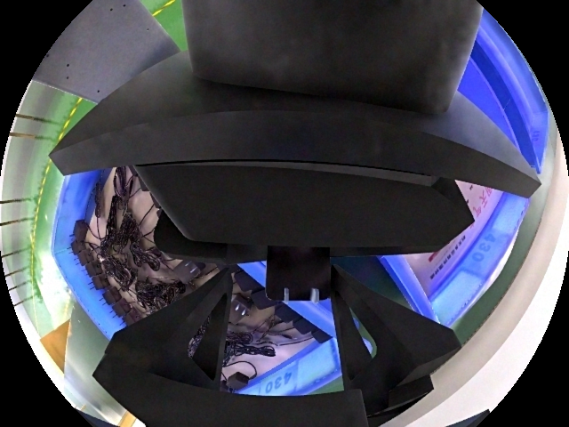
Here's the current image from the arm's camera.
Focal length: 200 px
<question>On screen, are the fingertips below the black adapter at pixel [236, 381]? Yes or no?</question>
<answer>No</answer>
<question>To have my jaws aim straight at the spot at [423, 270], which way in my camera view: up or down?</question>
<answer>Down</answer>
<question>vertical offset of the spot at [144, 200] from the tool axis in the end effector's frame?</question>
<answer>Down: 29 mm</answer>
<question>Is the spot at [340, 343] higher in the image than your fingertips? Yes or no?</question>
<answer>No</answer>
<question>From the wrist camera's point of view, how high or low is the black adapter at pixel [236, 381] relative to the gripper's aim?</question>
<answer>Down: 391 mm</answer>
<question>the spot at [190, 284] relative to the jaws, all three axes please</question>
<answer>Left: 161 mm, then down: 165 mm, then forward: 141 mm</answer>
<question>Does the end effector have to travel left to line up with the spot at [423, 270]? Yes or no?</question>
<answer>No</answer>
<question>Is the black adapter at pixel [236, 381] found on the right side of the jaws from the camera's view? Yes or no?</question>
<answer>No</answer>
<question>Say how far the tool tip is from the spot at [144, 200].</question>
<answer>324 mm</answer>
